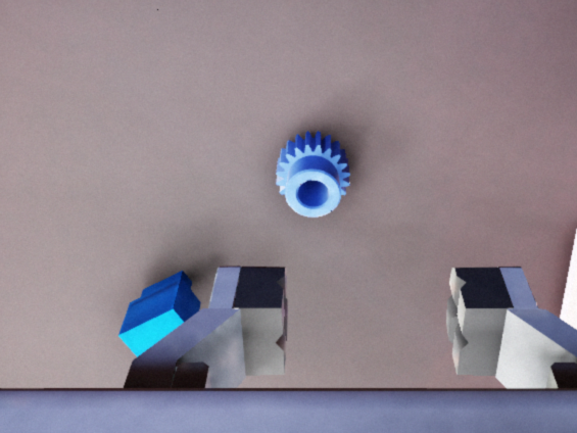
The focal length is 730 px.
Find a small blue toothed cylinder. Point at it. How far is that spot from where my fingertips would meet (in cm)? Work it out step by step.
Where the fingertips would meet: pixel (367, 288), depth ≈ 16.3 cm
Small blue toothed cylinder: pixel (316, 175), depth ≈ 20.5 cm
Forward = object depth − fingertip depth = 20.5 − 16.3 = 4.2 cm
Right of the fingertips ≈ -1.2 cm
Down from the fingertips ≈ -2.9 cm
Distance = √(forward² + right² + down²) = √(4.2² + (-1.2)² + (-2.9)²) = 5.2 cm
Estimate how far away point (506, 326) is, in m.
0.14
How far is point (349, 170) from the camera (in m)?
0.23
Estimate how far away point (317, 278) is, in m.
0.25
